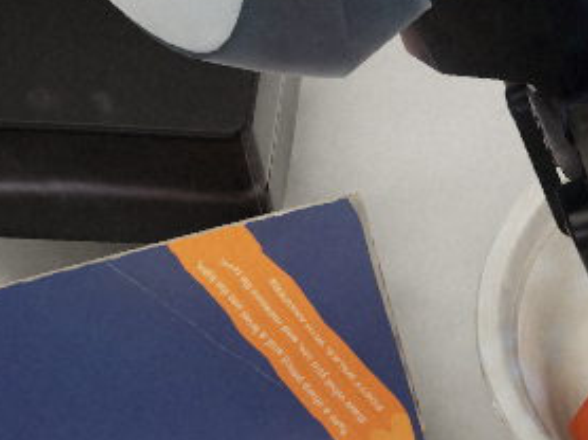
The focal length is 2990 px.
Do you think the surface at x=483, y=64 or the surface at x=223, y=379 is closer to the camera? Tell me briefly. Pretty sure it's the surface at x=483, y=64.
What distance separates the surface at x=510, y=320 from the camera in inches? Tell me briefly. About 36.3 inches from the camera.
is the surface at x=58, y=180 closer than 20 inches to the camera nope
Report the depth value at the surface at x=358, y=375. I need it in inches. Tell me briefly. Estimated at 36.4 inches.
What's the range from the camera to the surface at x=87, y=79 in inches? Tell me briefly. Approximately 37.9 inches.
